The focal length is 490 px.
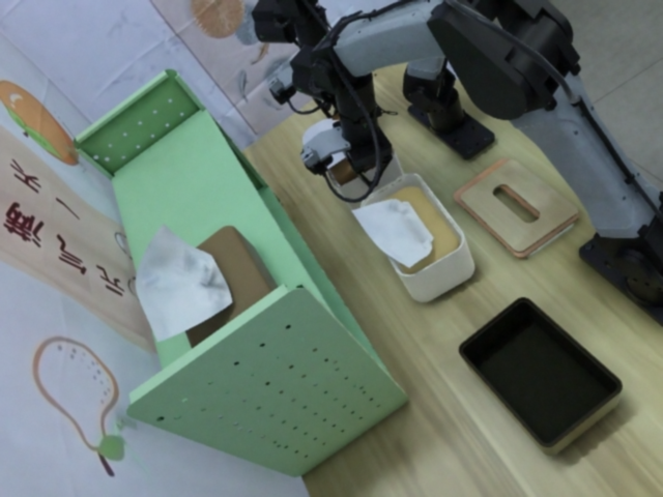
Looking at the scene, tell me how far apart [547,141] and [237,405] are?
42.1cm

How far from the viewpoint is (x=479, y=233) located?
0.805m

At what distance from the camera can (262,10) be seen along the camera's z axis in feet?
2.747

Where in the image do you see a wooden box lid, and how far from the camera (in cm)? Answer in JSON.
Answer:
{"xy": [539, 200], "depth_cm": 77.7}

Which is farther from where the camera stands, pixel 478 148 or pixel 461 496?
pixel 478 148

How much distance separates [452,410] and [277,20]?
68.1 cm

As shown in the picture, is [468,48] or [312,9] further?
[312,9]

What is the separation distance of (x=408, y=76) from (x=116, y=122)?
0.482 metres

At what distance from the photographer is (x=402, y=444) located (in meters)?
0.678

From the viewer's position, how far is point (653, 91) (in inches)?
66.29

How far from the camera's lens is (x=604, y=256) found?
0.685 m

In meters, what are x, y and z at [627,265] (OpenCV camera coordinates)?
(0.338, 0.020, 0.562)

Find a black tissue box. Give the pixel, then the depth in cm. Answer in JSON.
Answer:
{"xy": [554, 411], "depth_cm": 62.2}

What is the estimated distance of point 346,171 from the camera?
2.840ft

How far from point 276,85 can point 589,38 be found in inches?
63.60

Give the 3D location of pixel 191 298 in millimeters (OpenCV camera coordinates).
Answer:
(-138, 50, 485)

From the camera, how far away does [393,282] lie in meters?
0.821

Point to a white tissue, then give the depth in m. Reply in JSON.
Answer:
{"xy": [401, 227], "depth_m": 0.747}

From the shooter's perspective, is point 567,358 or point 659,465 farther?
point 567,358

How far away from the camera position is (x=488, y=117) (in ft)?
3.045
